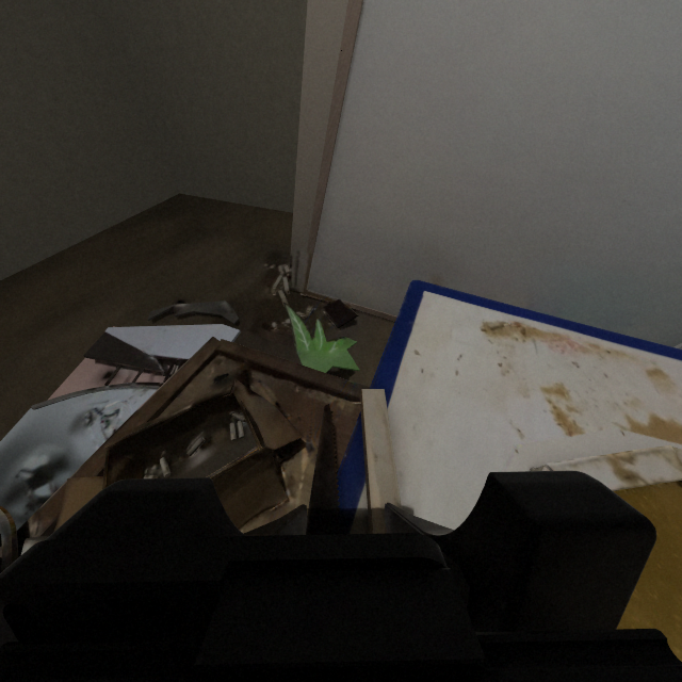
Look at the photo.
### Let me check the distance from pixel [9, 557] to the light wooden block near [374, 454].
35.1 centimetres

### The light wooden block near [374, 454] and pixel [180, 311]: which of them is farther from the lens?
Pixel [180, 311]

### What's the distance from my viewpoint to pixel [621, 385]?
30.7 centimetres

